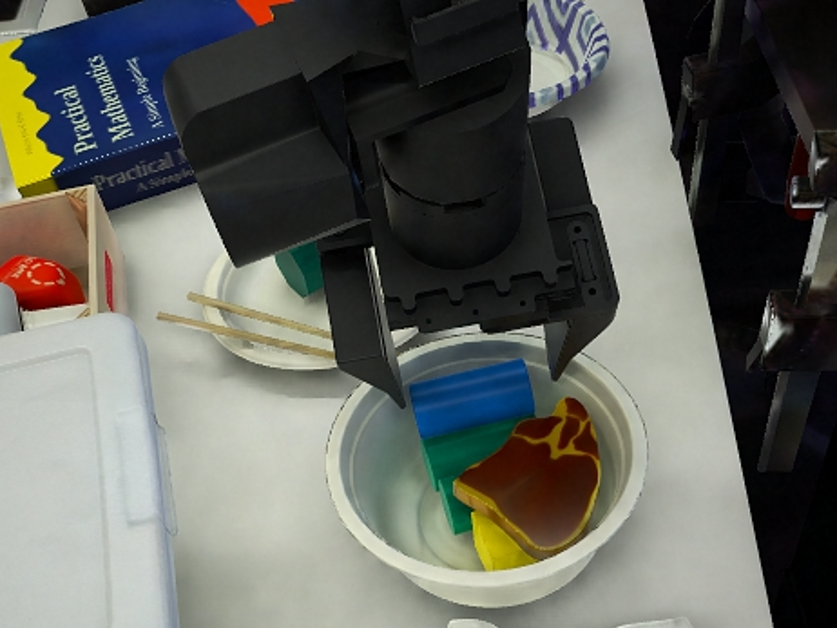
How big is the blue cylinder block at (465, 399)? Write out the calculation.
Actual size ≈ 6.0 cm
Edge pixels: (413, 412), (530, 385)
Apparent size = √((530 - 413)² + (412 - 385)²) = 120 px
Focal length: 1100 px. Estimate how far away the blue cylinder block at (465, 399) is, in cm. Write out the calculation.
Distance from the camera = focal length · actual size / apparent size = 1100 · 6.0 / 120 = 55.0 cm
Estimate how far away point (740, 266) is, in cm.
172.5
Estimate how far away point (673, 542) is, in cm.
55.1
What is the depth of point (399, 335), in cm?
63.5
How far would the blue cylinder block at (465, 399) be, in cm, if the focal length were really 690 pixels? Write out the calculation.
Distance from the camera = focal length · actual size / apparent size = 690 · 6.0 / 120 = 34.5 cm
